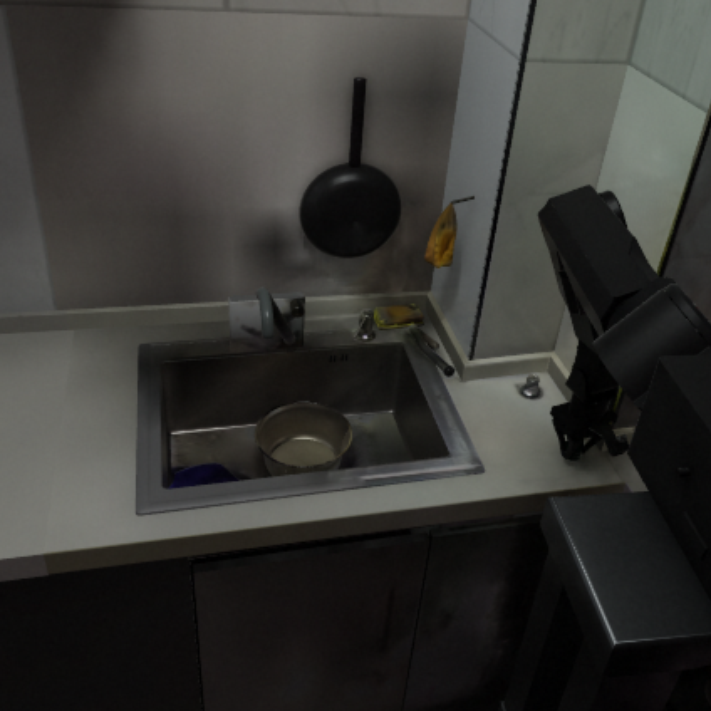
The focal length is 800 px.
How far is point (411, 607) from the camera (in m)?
1.496
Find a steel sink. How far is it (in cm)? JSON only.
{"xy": [391, 430], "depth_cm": 175.4}
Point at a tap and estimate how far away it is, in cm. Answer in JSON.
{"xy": [252, 329], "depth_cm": 160.8}
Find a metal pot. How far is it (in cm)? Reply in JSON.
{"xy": [285, 446], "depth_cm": 167.7}
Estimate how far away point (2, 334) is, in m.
1.612
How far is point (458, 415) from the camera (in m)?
1.523
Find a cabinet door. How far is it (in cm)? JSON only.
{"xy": [341, 609], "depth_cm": 144.6}
